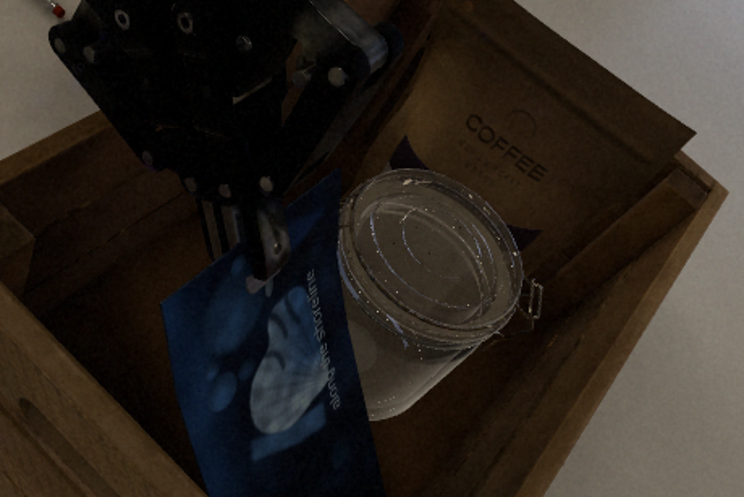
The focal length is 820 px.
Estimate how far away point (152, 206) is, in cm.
41.6
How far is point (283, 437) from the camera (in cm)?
33.7
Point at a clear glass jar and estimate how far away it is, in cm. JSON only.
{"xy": [410, 295], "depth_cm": 35.8}
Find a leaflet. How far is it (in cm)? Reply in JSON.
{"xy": [249, 382], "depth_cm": 31.2}
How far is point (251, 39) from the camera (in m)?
0.227
